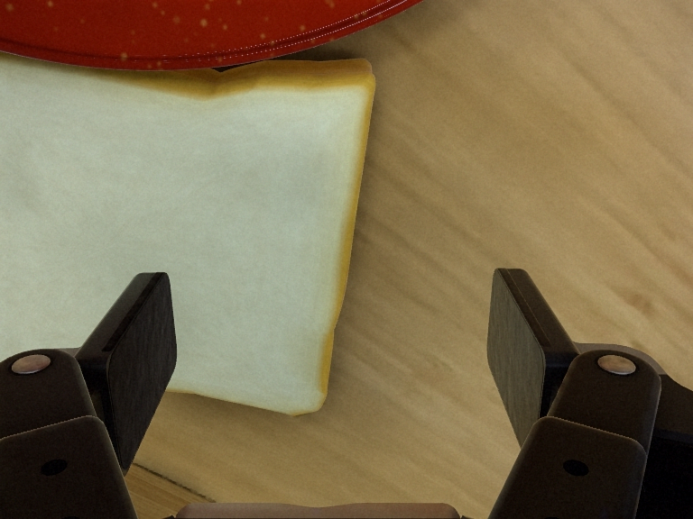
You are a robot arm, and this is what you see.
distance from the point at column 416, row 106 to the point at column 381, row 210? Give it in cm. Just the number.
3.3
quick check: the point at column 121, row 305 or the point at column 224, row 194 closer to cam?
point at column 121, row 305
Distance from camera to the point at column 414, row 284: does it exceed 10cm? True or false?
True.
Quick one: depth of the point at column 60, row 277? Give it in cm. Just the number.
18.8
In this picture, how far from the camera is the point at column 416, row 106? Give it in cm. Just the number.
18.4
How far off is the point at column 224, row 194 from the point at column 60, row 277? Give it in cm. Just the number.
5.6
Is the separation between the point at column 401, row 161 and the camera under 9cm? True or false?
False.
